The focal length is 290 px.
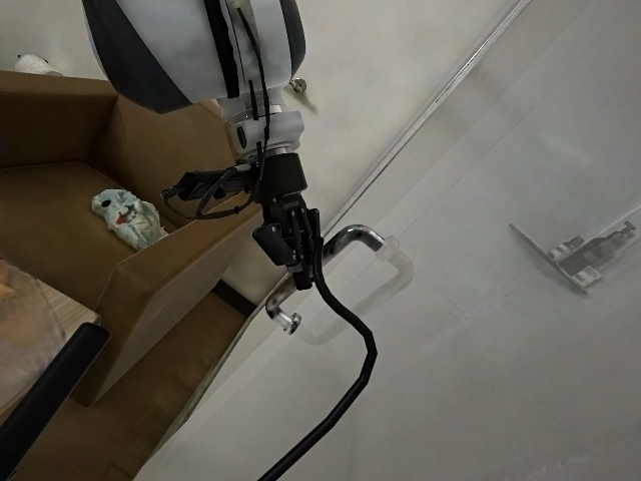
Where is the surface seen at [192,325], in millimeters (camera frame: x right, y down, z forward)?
(-611, 405, 1395)

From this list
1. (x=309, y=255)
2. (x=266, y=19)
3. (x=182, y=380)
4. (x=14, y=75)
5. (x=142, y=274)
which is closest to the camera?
(x=266, y=19)

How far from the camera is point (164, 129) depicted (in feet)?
3.54

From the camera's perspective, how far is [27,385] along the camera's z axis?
0.36 m

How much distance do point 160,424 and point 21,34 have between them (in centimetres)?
170.3

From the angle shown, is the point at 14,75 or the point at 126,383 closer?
the point at 14,75

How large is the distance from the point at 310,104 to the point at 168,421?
1.29 m

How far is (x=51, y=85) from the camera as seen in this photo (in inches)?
34.84

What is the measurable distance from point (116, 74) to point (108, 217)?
0.84 m

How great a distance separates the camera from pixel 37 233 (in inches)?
30.89

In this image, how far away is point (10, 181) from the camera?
85.5 centimetres

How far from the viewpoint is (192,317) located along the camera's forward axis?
1424 millimetres

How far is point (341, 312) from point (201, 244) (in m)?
0.75

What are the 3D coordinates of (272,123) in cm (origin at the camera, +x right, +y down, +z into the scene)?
(-4.8, -11.8, 29.4)

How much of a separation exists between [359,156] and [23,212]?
106.5cm

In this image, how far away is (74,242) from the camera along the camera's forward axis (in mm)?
831

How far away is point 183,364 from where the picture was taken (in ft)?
4.08

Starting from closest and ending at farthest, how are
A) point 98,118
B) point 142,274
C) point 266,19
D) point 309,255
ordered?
point 266,19 → point 309,255 → point 142,274 → point 98,118

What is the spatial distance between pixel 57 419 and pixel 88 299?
18.99 inches

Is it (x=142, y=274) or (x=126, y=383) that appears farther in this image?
(x=126, y=383)

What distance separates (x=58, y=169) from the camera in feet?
3.32

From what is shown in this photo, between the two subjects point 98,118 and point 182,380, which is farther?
point 182,380

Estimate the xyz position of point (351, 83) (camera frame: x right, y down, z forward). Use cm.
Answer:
(11.1, -56.9, 105.7)
